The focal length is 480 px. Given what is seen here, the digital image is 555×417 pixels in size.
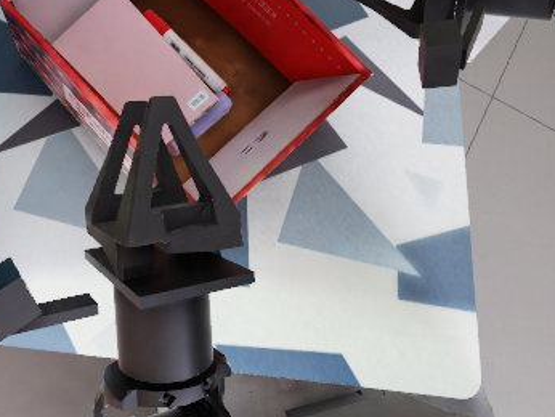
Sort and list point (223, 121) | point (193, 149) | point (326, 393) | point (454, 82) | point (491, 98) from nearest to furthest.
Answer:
point (193, 149) → point (454, 82) → point (223, 121) → point (326, 393) → point (491, 98)

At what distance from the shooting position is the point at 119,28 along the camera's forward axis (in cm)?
47.4

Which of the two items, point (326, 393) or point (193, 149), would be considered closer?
point (193, 149)

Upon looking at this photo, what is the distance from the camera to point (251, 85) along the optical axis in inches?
22.25

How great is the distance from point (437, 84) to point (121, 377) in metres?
0.293

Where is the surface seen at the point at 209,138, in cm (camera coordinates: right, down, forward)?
(-8.1, -8.0, 54.2)

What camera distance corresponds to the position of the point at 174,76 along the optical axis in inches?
18.81

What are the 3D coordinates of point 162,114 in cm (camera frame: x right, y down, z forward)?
(-6.2, -5.0, 24.6)

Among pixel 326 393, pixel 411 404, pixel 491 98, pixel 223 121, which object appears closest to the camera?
pixel 223 121

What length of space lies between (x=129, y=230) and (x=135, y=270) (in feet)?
0.118

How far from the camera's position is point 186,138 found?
254 millimetres

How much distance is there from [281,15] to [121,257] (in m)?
0.336

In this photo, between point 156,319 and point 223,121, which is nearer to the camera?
point 156,319

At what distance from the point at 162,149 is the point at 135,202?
0.262 feet

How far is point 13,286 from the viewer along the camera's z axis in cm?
21.8

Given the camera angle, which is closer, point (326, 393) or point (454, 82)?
point (454, 82)

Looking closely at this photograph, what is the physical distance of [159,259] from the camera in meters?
0.288

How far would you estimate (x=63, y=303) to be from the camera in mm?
256

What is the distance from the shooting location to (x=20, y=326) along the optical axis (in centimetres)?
22.3

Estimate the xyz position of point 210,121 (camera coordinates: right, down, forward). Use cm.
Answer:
(-7.5, -9.5, 51.3)

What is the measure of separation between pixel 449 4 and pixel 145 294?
1.065 ft

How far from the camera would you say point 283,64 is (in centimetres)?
54.7

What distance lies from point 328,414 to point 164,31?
530 millimetres
